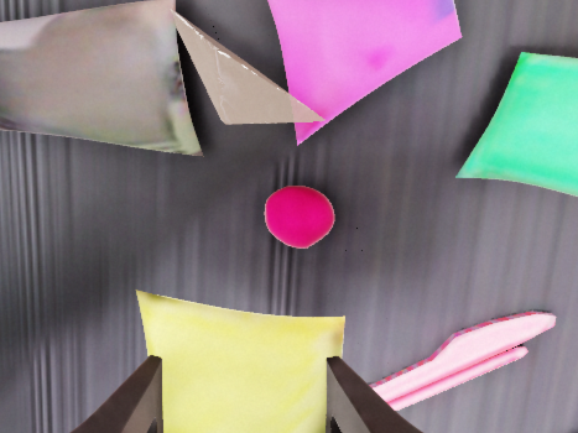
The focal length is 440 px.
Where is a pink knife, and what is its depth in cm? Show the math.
Position in the image: (438, 366)
Opposite edges: (454, 332), (468, 366)
Size in the image = sqrt((468 - 454)^2 + (366 - 332)^2) = 37 px
True size ≈ 1.6 cm
Distance from the camera = focal length * true size / size in the image = 440 * 1.6 / 37 = 19.0 cm
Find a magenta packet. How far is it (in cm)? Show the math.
Position in the image: (340, 37)
Opposite edges: (284, 66), (455, 10)
Size in the image = sqrt((455 - 284)^2 + (66 - 10)^2) = 180 px
True size ≈ 6.0 cm
Distance from the camera = focal length * true size / size in the image = 440 * 6.0 / 180 = 14.7 cm
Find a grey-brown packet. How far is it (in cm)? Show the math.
Position in the image: (48, 63)
Opposite edges: (137, 1), (156, 150)
Size in the image = sqrt((156 - 137)^2 + (150 - 1)^2) = 150 px
True size ≈ 5.0 cm
Distance from the camera = focal length * true size / size in the image = 440 * 5.0 / 150 = 14.7 cm
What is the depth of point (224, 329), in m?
0.10
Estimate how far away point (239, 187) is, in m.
0.18
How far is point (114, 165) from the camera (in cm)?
17.7
